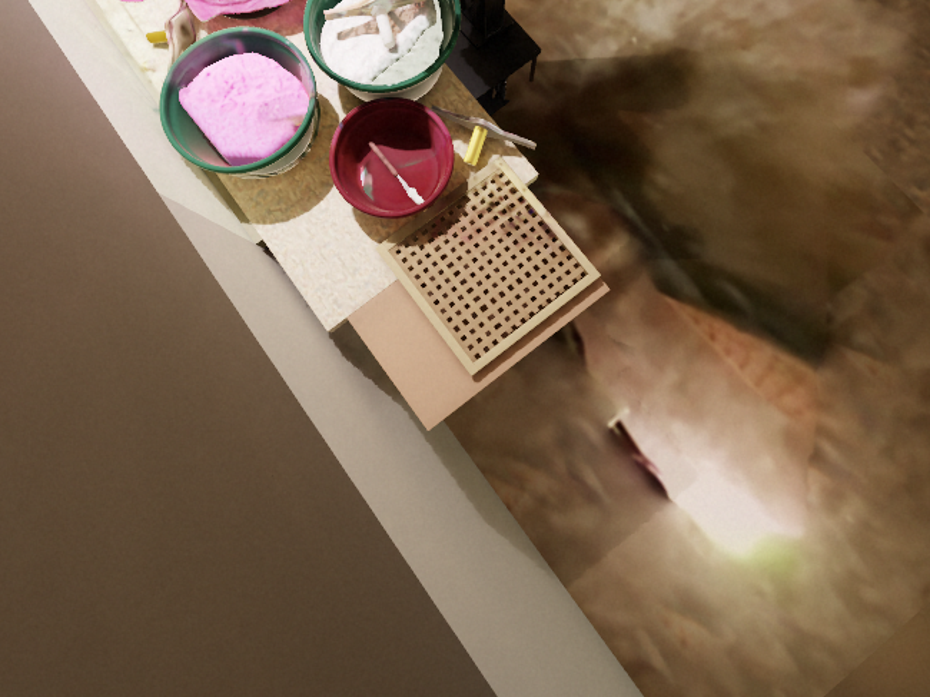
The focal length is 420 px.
The lattice tray is roughly 15.7 inches across.
Side to side, the width of the dark red container seen at (355,168) is about 12.1 inches.
The lattice tray seen at (485,178) lies at a distance from the dark red container seen at (355,168) of about 13.4 inches.
